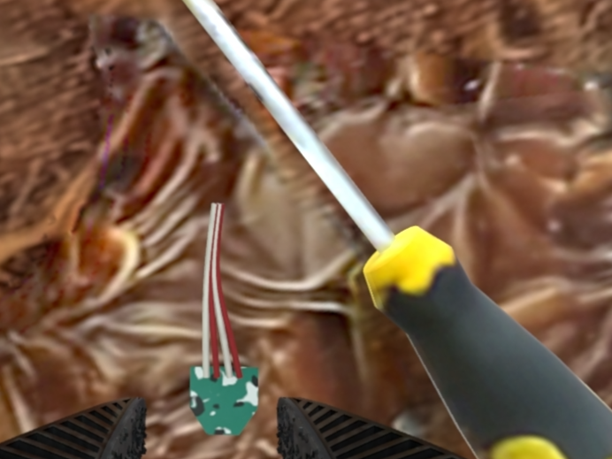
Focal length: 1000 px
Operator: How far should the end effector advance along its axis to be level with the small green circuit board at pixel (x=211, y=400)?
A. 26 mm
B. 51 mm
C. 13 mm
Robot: A
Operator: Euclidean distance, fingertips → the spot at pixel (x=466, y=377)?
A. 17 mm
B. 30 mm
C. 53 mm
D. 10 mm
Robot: C
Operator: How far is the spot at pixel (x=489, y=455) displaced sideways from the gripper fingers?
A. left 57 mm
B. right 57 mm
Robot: B
